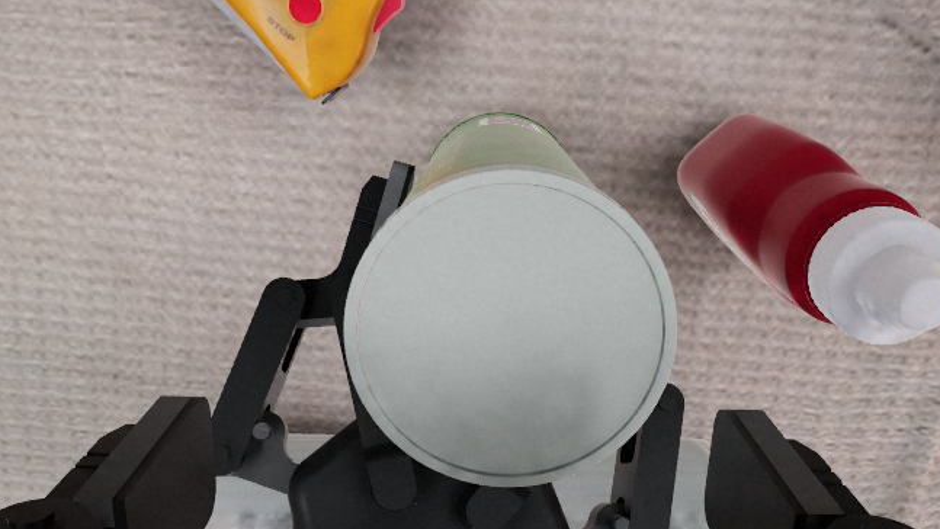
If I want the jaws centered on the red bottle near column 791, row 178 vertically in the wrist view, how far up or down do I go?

up 25 mm

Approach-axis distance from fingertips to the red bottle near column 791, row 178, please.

~142 mm

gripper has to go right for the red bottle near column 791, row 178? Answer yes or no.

yes

